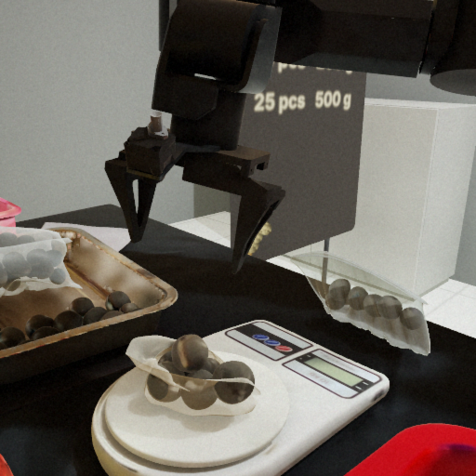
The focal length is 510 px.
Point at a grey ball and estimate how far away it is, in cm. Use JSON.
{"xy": [187, 351], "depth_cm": 37.0}
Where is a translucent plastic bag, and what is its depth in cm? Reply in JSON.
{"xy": [145, 350], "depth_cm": 40.1}
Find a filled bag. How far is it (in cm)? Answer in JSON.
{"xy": [33, 264], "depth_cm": 59.0}
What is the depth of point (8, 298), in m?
0.617
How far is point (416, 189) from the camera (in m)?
2.221
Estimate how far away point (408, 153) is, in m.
2.212
